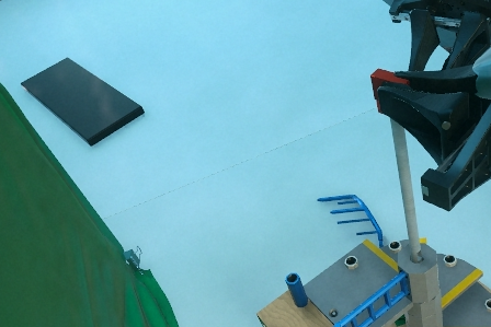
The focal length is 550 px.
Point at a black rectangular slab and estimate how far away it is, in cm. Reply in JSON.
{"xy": [67, 81], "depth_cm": 135.9}
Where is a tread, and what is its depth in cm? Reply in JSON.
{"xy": [412, 322], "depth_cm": 59.2}
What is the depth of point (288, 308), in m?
0.59
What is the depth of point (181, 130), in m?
1.14
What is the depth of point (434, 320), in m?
0.59
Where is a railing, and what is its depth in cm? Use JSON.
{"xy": [346, 196], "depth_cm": 89.7}
